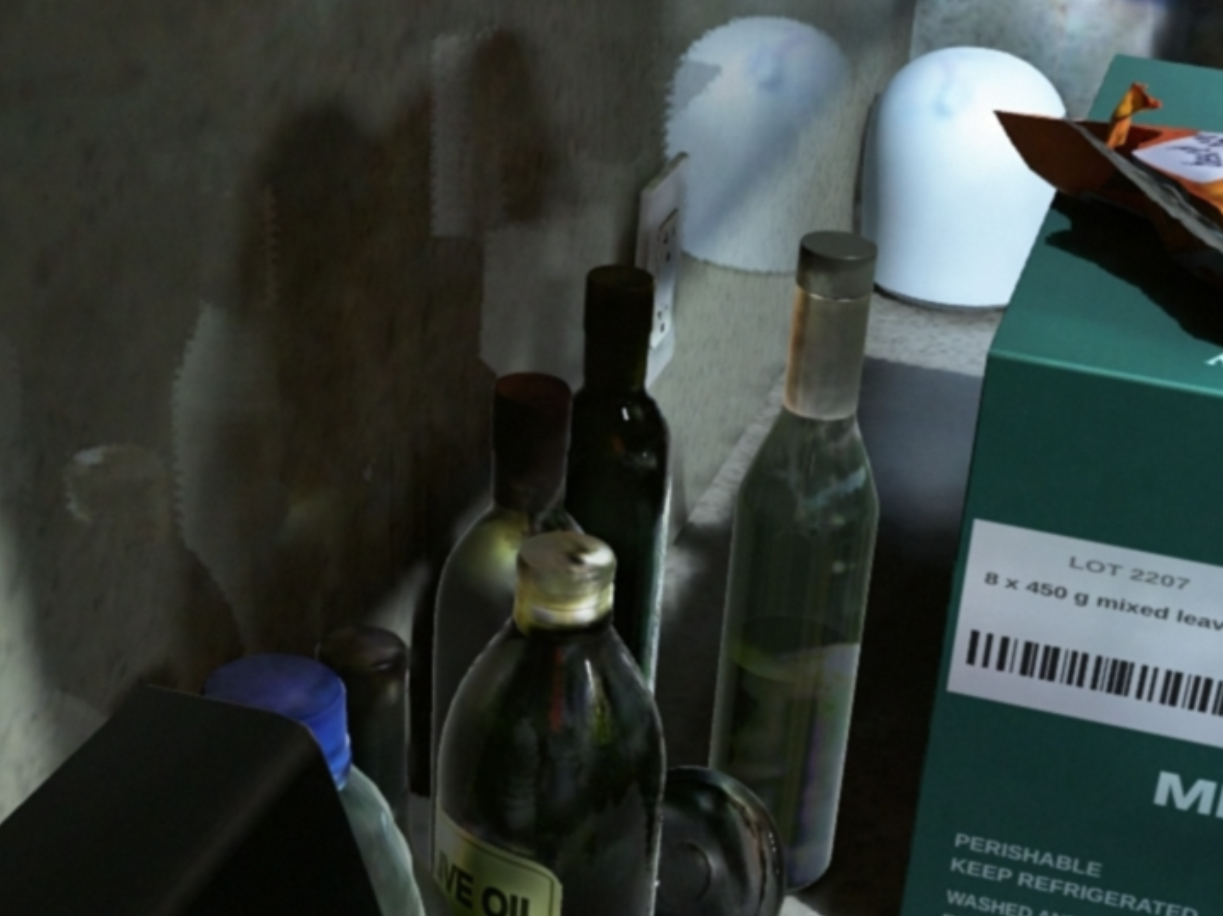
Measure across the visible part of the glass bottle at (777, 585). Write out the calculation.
Real size ≈ 6.1 cm
Edge pixels: (727, 579), (866, 596)
Size in the image = √((866 − 727)² + (596 − 579)²) = 140 px
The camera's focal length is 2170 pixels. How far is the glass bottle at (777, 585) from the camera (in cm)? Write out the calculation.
Depth = focal length × real size / size in the image = 2170 × 6.1 / 140 = 94.5 cm
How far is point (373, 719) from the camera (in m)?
0.703
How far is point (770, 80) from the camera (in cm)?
131.5
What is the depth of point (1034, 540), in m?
0.856
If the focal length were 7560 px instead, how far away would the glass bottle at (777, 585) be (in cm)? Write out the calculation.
Depth = focal length × real size / size in the image = 7560 × 6.1 / 140 = 329.4 cm
